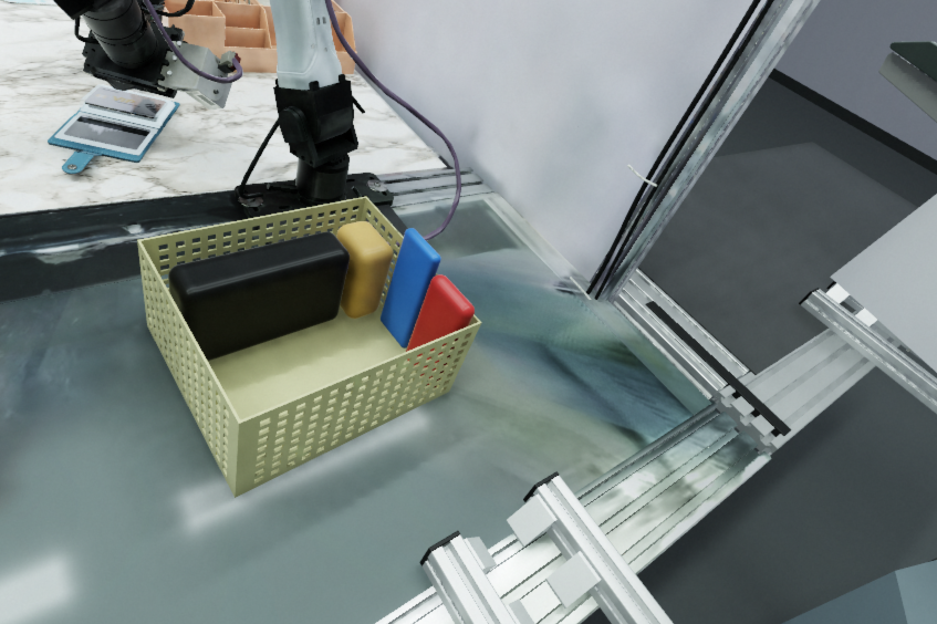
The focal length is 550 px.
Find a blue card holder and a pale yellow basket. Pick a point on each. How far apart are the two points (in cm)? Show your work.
Blue card holder: pixel (74, 144), depth ≈ 69.0 cm
Pale yellow basket: pixel (271, 426), depth ≈ 40.1 cm
Gap in the image plane ≈ 43.9 cm
Depth gap = 69.0 - 40.1 = 28.9 cm
Total distance = √(gap in the image plane² + depth gap²) = √(43.9² + 28.9²) = 52.6 cm
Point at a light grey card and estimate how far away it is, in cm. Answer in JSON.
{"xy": [112, 94], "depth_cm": 76.5}
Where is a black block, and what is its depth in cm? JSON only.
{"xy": [314, 277], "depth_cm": 52.6}
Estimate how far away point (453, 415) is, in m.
0.560
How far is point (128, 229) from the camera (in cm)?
61.6
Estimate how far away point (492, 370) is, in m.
0.620
